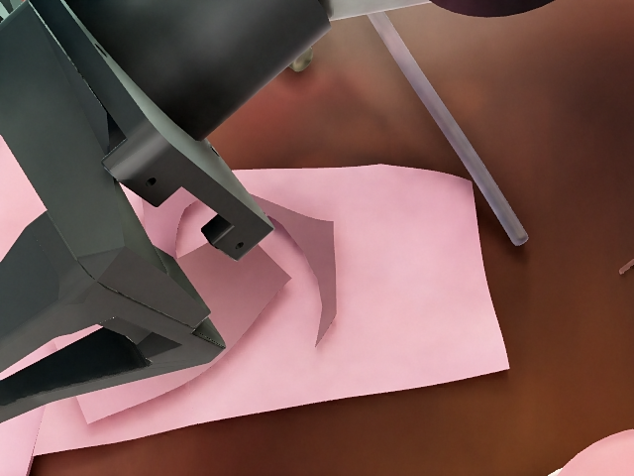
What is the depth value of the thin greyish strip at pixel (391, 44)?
38.3 centimetres

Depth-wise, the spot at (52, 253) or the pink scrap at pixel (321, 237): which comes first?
The spot at (52, 253)

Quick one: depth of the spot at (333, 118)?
41.1 centimetres

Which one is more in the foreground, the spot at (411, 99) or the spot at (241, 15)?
The spot at (241, 15)

